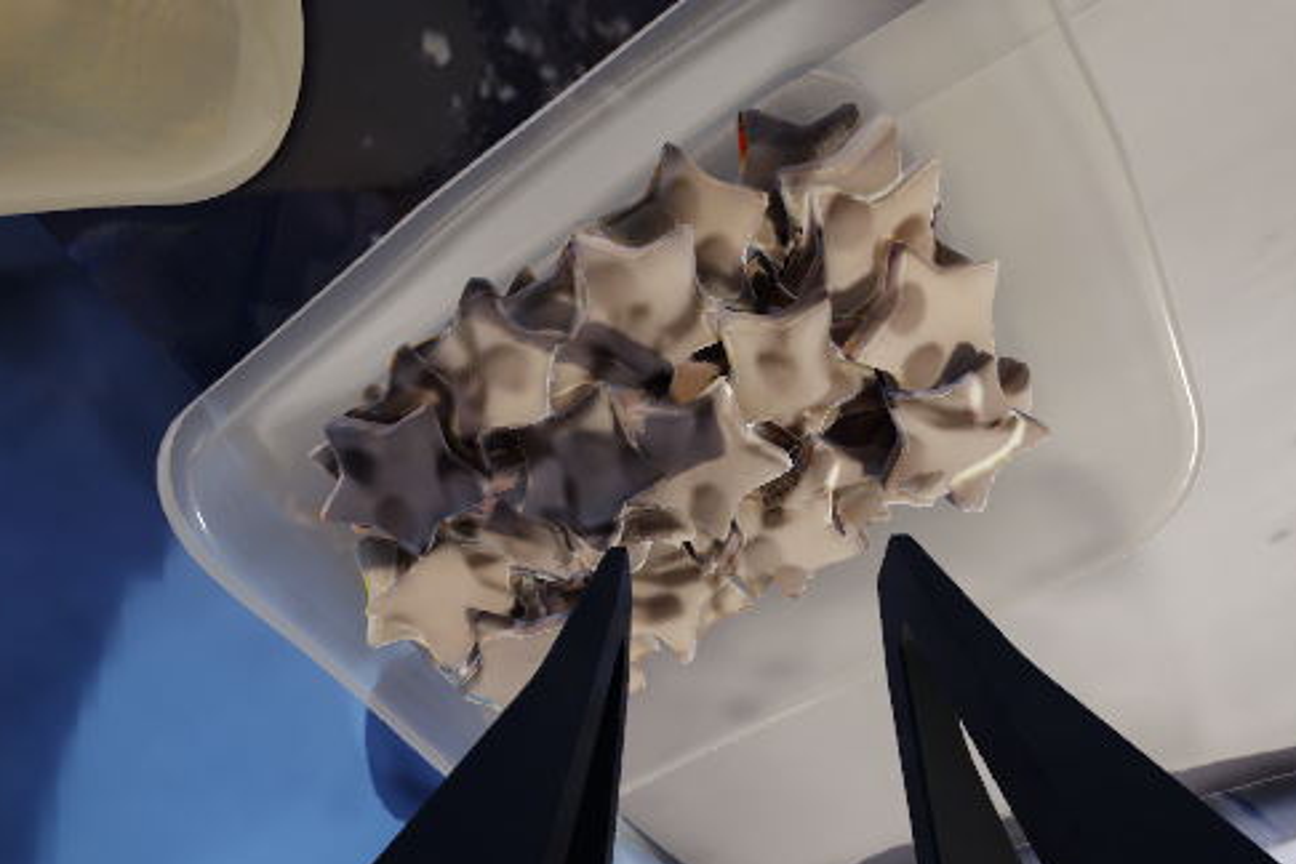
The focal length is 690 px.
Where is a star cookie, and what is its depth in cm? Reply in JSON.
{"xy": [673, 441], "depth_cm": 14.5}
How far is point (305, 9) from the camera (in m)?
0.154
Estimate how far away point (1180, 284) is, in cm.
16.4
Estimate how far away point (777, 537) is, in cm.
16.4
